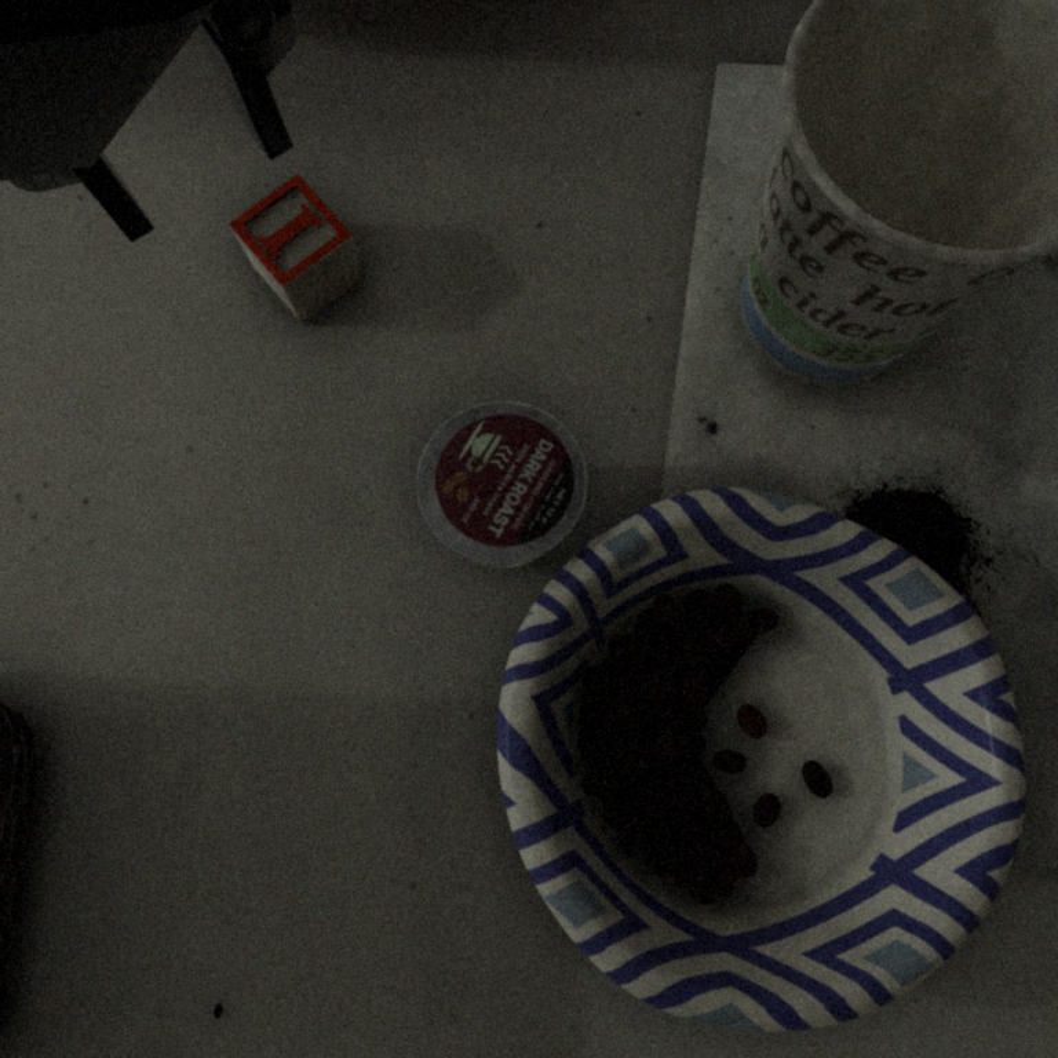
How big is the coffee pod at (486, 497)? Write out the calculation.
True span ≈ 5.1 cm
Edges: (442, 542), (561, 423)
Apparent span = √((561 - 442)² + (542 - 423)²) = 168 px
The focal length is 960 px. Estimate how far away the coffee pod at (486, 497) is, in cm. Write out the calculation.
Distance = focal length × true span / apparent span = 960 × 5.1 / 168 = 29.1 cm
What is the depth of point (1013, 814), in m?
0.268
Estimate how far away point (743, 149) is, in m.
0.355
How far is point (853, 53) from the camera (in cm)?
26.8
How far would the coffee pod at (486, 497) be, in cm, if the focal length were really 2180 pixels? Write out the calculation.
Distance = focal length × true span / apparent span = 2180 × 5.1 / 168 = 66.2 cm
